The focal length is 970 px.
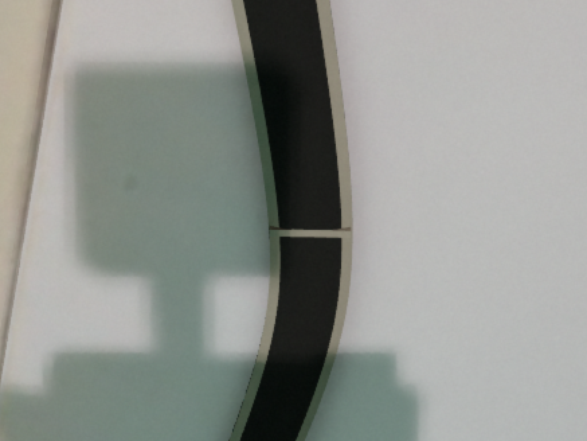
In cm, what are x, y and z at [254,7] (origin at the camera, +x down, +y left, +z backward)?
(-4.2, 0.8, -19.0)

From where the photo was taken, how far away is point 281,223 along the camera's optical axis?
220 mm

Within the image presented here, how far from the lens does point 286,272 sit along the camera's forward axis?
0.228 m

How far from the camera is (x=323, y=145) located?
0.207 m

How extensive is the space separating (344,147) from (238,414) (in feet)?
0.289

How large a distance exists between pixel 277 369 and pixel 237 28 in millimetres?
92

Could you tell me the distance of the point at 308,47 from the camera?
0.638 ft

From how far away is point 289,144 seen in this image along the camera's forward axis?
0.208 metres

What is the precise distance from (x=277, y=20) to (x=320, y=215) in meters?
0.048

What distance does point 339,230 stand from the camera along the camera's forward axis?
22.0cm

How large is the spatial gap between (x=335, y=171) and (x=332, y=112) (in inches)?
0.57

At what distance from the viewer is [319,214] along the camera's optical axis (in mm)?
218

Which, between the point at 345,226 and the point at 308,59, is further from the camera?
the point at 345,226

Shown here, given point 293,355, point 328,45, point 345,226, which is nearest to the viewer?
point 328,45

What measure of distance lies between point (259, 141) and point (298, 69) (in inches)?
0.80

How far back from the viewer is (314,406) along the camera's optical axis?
0.835 ft

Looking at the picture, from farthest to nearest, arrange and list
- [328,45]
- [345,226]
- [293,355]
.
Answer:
[293,355] > [345,226] > [328,45]

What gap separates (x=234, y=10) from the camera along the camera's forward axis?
0.192 m

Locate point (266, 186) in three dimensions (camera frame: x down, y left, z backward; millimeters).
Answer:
(-8, 6, -216)

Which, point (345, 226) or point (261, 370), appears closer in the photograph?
point (345, 226)

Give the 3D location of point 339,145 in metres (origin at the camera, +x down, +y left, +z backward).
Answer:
(-0.016, -0.010, -0.208)
